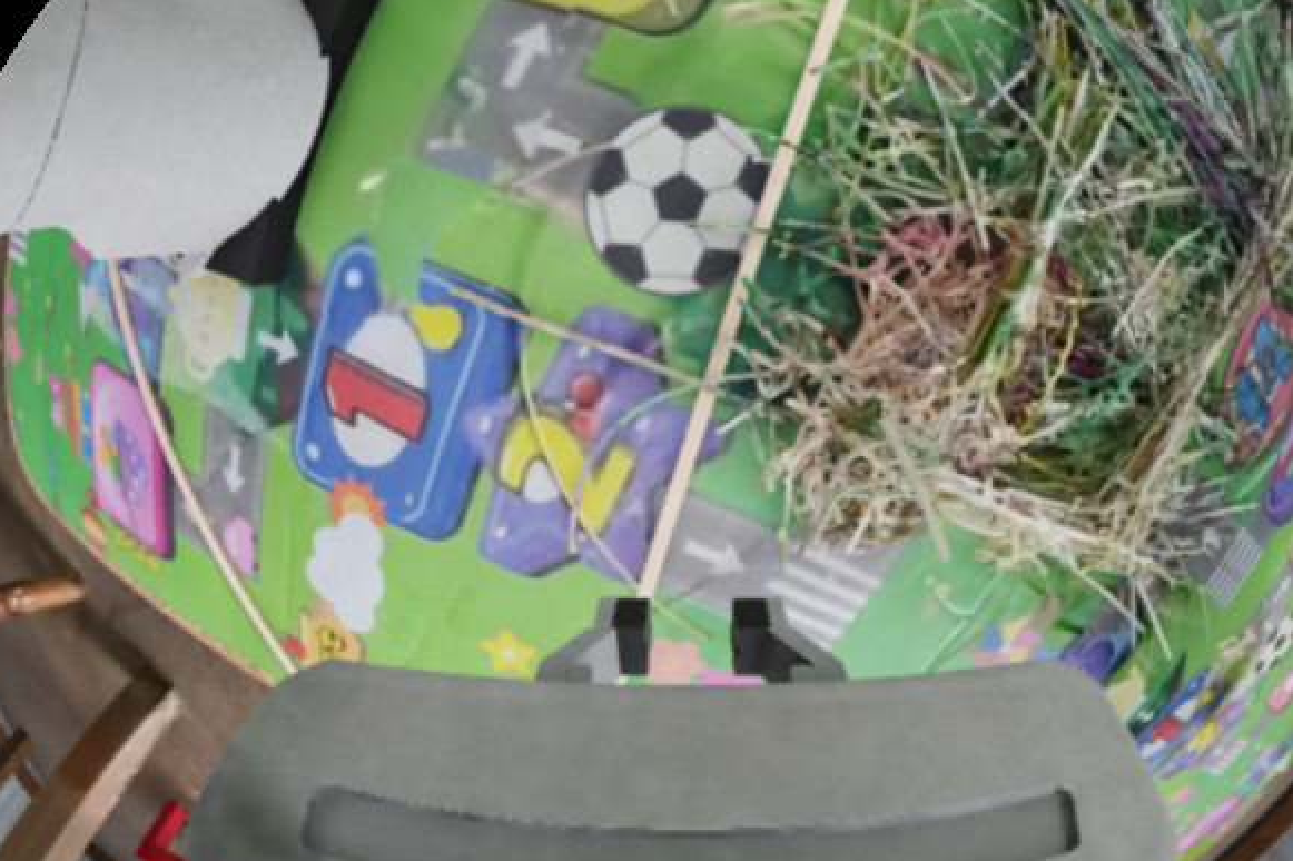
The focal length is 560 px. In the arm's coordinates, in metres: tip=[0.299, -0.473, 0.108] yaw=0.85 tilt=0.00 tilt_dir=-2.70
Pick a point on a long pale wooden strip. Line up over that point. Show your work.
Long pale wooden strip: pixel (695, 419)
Going straight down, the gripper lands at: (691, 467)
Error right in the image ≈ 0.002 m
Error up in the image ≈ 0.025 m
Image right, in the arm's axes = (cos(yaw), sin(yaw)) = (cos(0.85), sin(0.85)) = (0.660, 0.751)
Image up, in the arm's axes = (-sin(yaw), cos(yaw)) = (-0.751, 0.660)
Move = error right · image right + error up · image up = 0.002 · (0.660, 0.751) + 0.025 · (-0.751, 0.660) = (-0.017, 0.018) m
Target = tip + move = (0.299, -0.473) + (-0.017, 0.018) = (0.282, -0.455) m
Length of the move = √((-0.017)² + 0.018²) = 0.025 m
Lined up before the move (within 0.02 m)? 0.025 ≥ 0.02, so no
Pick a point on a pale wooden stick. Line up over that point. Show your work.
Pale wooden stick: pixel (132, 334)
Going straight down, the gripper lands at: (691, 467)
Error right in the image ≈ -0.393 m
Error up in the image ≈ 0.105 m
Image right, in the arm's axes = (cos(yaw), sin(yaw)) = (cos(0.85), sin(0.85)) = (0.660, 0.751)
Image up, in the arm's axes = (-sin(yaw), cos(yaw)) = (-0.751, 0.660)
Move = error right · image right + error up · image up = -0.393 · (0.660, 0.751) + 0.105 · (-0.751, 0.660) = (-0.338, -0.226) m
Target = tip + move = (0.299, -0.473) + (-0.338, -0.226) = (-0.039, -0.699) m
Length of the move = √((-0.338)² + (-0.226)²) = 0.407 m
Lined up before the move (within 0.02 m)? 0.407 ≥ 0.02, so no
